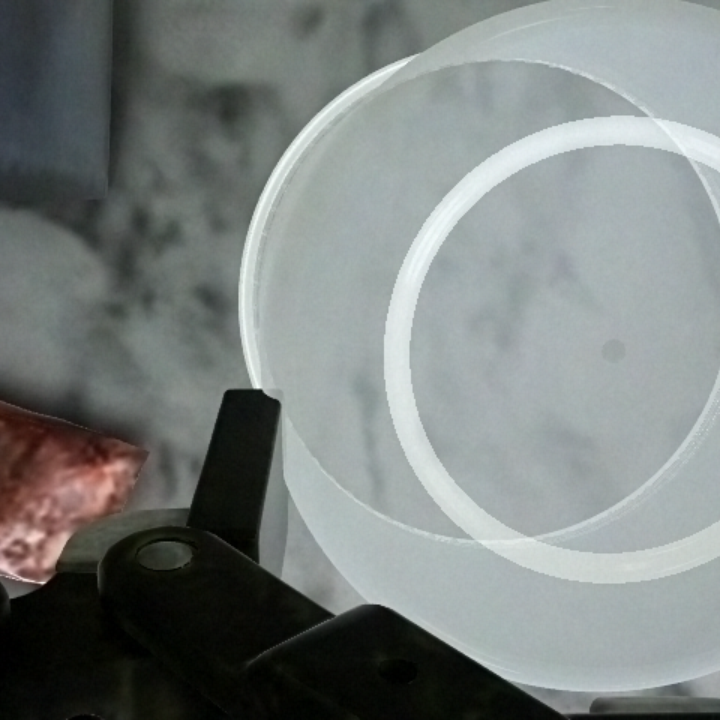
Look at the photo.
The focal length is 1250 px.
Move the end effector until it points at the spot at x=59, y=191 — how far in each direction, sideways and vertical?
89 mm left and 15 mm up to line up with the spot at x=59, y=191.
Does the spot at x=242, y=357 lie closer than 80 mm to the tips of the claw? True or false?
false
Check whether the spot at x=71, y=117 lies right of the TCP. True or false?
false
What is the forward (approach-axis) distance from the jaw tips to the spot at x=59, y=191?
Around 75 mm forward.
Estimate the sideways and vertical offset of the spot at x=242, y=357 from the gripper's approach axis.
In the end effector's frame, pointing the fingers straight at the spot at x=242, y=357 calls for a shift of 62 mm left and 33 mm down.
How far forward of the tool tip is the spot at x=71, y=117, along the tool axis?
85 mm in the pointing direction.
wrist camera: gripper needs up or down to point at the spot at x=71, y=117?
Go up to aim at the spot at x=71, y=117.
